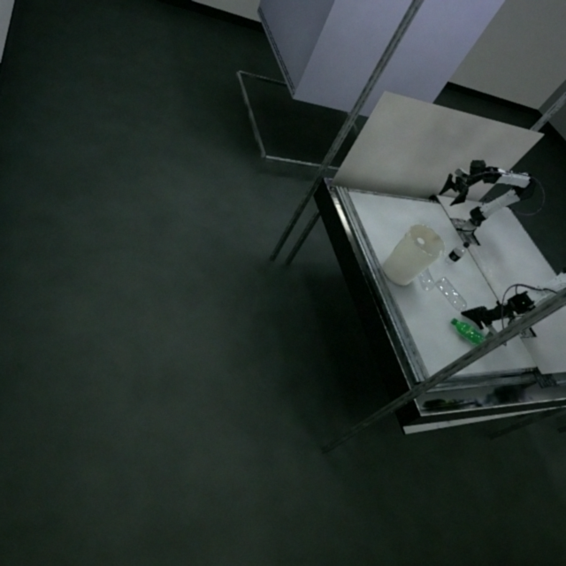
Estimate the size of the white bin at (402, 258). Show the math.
True size ≈ 30.2 cm
Opposite edges: (389, 278), (435, 231)
Apparent size = √((435 - 389)² + (278 - 231)²) = 66 px
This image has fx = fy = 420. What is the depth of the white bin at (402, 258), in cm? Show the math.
Depth = focal length × true size / apparent size = 420 × 30.2 / 66 = 192.2 cm
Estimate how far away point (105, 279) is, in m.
2.313
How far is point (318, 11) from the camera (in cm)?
256.0
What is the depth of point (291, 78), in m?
2.882
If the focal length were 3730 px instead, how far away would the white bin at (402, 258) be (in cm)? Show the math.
Depth = focal length × true size / apparent size = 3730 × 30.2 / 66 = 1706.8 cm
